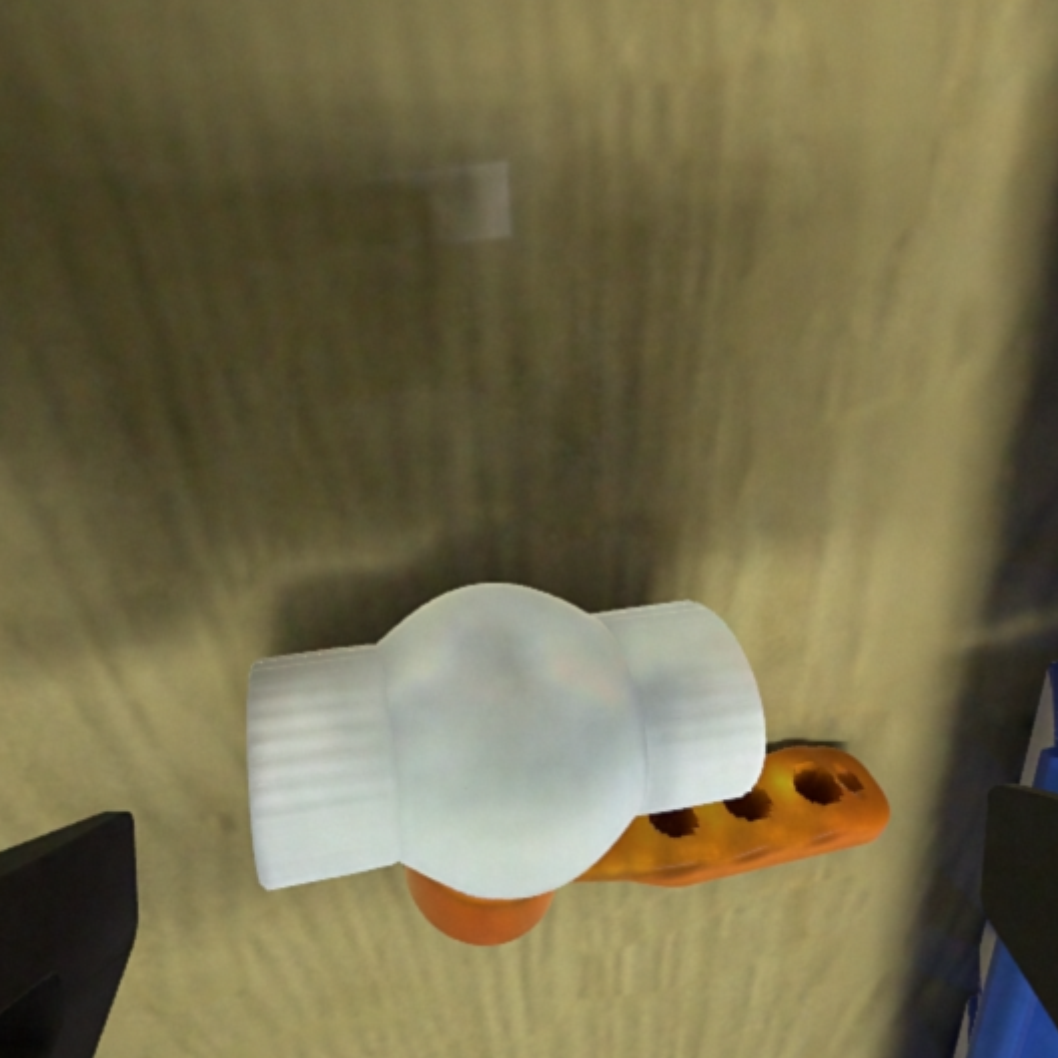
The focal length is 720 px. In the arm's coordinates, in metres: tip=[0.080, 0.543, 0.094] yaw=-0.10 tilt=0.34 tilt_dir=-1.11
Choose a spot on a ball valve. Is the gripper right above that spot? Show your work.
Ball valve: at (652, 718)
Spot straight below the gripper: (527, 770)
Offset right in the image ≈ 0.020 m
Offset up in the image ≈ -0.002 m
Image right, in the arm's axes = (cos(yaw), sin(yaw)) = (cos(-0.10), sin(-0.10)) = (0.995, -0.100)
Image up, in the arm's axes = (-sin(yaw), cos(yaw)) = (0.100, 0.995)
Move = offset right × image right + offset up × image up = 0.020 × (0.995, -0.100) + (-0.002) × (0.100, 0.995) = (0.020, -0.004) m
New position = tip + move = (0.080, 0.543) + (0.020, -0.004) = (0.100, 0.539) m
Distance to move = √(0.020² + (-0.004)²) = 0.02040 m
Lined up (within 0.02 m)? 0.02040 ≥ 0.02, so no
